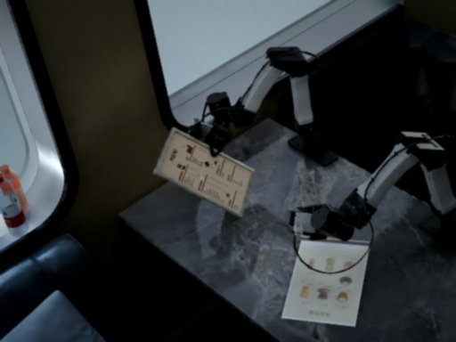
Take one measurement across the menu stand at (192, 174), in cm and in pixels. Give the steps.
Actual size ~ 30.3 cm
Opposite edges: (159, 157), (245, 203)
Apparent size = sqrt((245 - 159)**2 + (203 - 157)**2) = 98 px
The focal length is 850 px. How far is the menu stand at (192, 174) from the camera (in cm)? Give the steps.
Distance = focal length * actual size / apparent size = 850 * 30.3 / 98 = 262.8 cm
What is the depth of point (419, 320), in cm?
236.7
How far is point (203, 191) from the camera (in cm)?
259.3
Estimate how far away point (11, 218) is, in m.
2.620
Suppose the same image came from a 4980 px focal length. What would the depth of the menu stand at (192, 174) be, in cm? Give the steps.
Distance = focal length * actual size / apparent size = 4980 * 30.3 / 98 = 1539.7 cm
